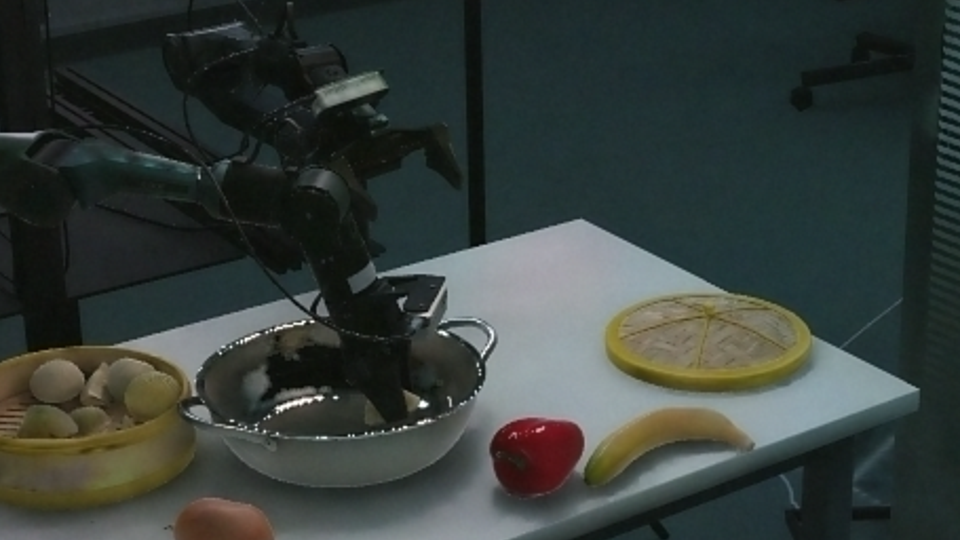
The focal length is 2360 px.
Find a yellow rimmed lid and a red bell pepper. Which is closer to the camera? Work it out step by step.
Yellow rimmed lid: at (760, 334), depth ≈ 250.3 cm
Red bell pepper: at (534, 473), depth ≈ 219.4 cm
Depths: 219.4 < 250.3
Closer to the camera: red bell pepper
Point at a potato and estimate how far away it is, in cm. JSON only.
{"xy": [220, 530], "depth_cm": 204.6}
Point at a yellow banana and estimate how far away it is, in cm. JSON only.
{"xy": [621, 450], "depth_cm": 225.2}
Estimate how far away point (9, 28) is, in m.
2.480
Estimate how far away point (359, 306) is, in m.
2.258
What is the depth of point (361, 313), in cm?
226.0
